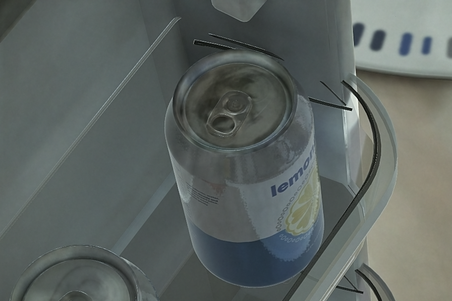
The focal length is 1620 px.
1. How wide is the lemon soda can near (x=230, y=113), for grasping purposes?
Close to 0.064 metres.
